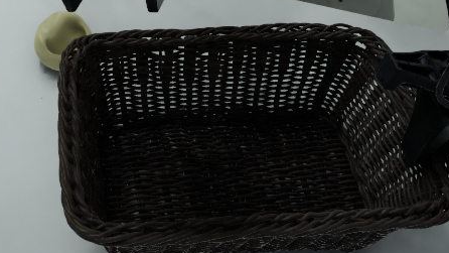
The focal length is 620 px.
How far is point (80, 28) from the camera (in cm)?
64.9
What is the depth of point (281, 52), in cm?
56.4
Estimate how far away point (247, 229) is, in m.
0.422
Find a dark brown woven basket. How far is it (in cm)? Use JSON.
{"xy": [329, 231], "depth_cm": 42.7}
